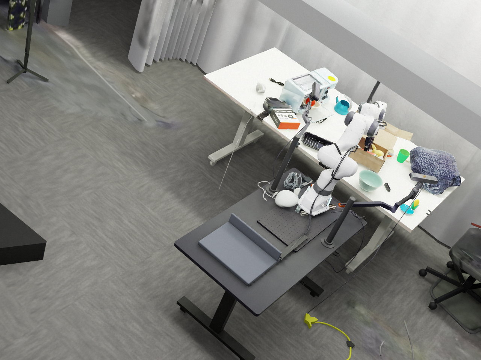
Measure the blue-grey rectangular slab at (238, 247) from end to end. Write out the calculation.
Actual span ~ 37.2 cm
Edge pixels: (217, 229), (266, 271)
Span in pixels = sqrt((266 - 217)**2 + (271 - 229)**2) = 65 px
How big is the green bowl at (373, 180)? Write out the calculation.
Actual span ~ 16.3 cm
Edge pixels: (358, 180), (382, 180)
Span in pixels = 382 - 358 = 24 px
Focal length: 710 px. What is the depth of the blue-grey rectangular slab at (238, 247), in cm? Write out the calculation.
Depth = focal length * actual span / span in pixels = 710 * 37.2 / 65 = 406.3 cm
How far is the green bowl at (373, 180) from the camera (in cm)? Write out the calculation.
Depth = focal length * actual span / span in pixels = 710 * 16.3 / 24 = 482.2 cm
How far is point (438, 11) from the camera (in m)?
5.092
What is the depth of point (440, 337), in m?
4.984
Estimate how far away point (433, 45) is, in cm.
520.4
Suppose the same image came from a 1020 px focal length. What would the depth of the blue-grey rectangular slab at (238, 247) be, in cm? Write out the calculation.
Depth = focal length * actual span / span in pixels = 1020 * 37.2 / 65 = 583.8 cm
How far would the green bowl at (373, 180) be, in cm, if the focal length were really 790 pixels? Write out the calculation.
Depth = focal length * actual span / span in pixels = 790 * 16.3 / 24 = 536.5 cm
